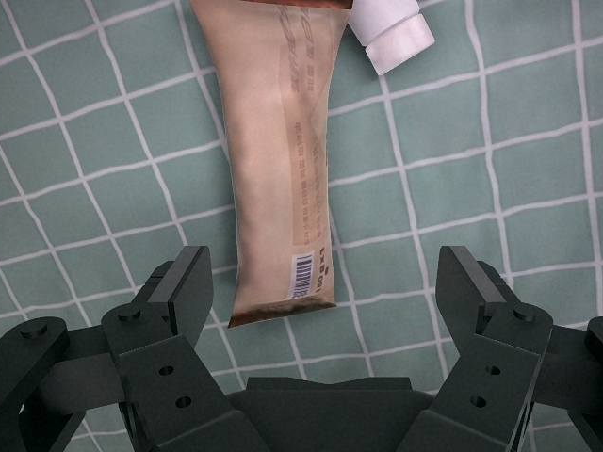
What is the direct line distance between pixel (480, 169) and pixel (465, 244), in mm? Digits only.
45

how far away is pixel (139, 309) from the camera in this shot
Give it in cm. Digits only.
10.5

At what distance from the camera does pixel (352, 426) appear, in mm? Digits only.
75

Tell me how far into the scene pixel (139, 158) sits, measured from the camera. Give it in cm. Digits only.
28.0

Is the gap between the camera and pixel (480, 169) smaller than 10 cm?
no

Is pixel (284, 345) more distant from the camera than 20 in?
no

